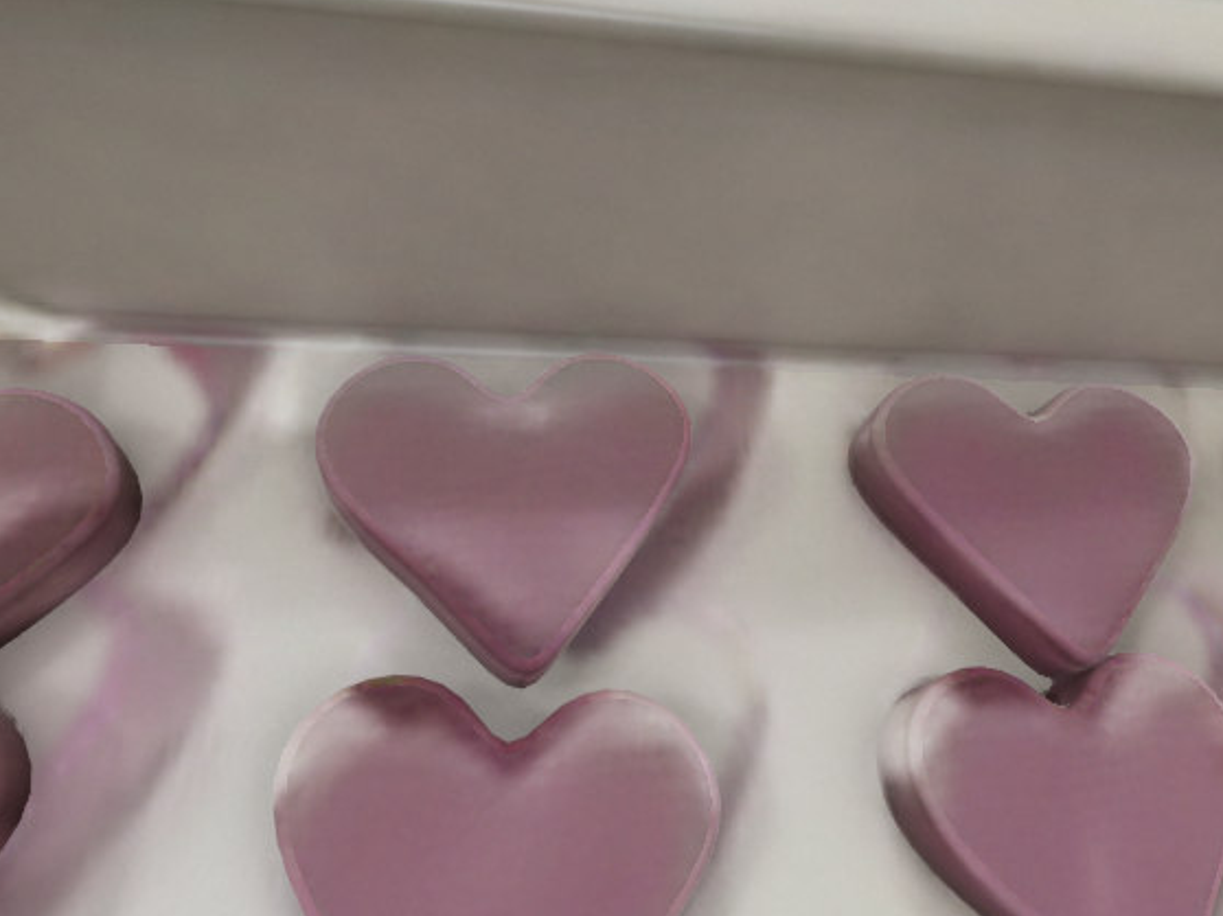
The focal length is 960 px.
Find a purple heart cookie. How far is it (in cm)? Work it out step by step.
Position in the image: (976, 470)
Edge pixels: (924, 375), (1148, 589)
Apparent span = √((1148 − 924)² + (589 − 375)²) = 310 px
True span ≈ 3.8 cm
Distance from the camera = focal length × true span ÷ apparent span = 960 × 3.8 ÷ 310 = 11.8 cm
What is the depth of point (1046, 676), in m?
0.122
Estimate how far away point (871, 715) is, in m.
0.116
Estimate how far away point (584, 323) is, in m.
0.127
